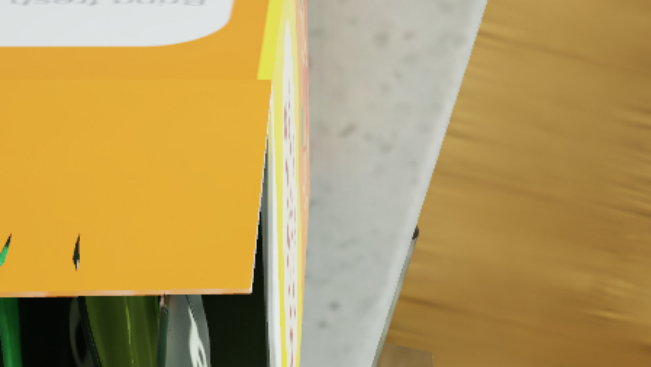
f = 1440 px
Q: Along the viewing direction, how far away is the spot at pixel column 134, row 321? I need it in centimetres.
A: Roughly 16.0 centimetres
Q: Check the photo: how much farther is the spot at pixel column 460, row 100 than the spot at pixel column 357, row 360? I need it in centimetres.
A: Roughly 96.6 centimetres
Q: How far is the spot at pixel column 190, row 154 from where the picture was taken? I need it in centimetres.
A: Roughly 13.8 centimetres
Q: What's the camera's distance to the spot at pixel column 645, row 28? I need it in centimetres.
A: Roughly 122.6 centimetres
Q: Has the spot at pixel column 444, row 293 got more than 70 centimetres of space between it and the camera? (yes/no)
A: Yes
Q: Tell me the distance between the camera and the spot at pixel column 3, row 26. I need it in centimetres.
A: Roughly 16.6 centimetres
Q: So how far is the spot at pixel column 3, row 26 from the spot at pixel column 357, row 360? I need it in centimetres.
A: Roughly 14.6 centimetres
